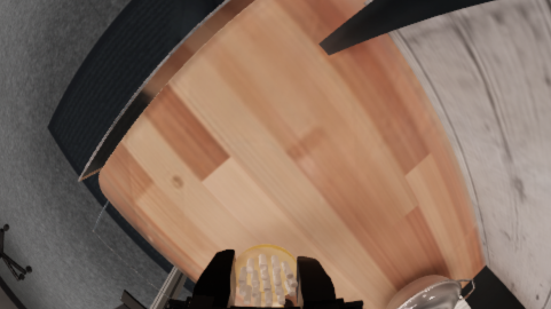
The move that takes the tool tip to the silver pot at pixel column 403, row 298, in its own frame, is five inches right, three inches down and one inch forward.
